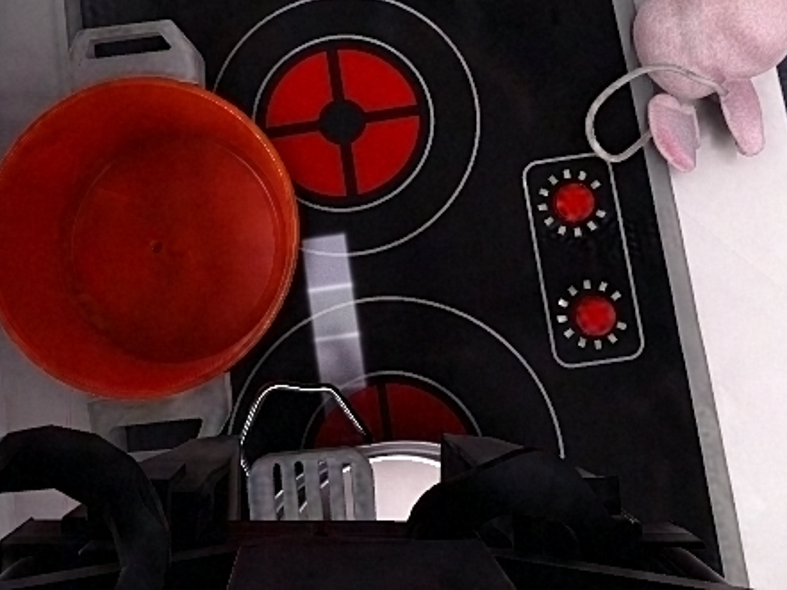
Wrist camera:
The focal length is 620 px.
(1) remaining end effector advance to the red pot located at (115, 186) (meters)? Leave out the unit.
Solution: 0.061
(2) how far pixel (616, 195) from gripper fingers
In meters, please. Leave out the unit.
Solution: 0.130
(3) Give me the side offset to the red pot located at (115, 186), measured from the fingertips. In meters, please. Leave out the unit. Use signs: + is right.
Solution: -0.071
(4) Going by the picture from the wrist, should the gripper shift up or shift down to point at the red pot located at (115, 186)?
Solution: up
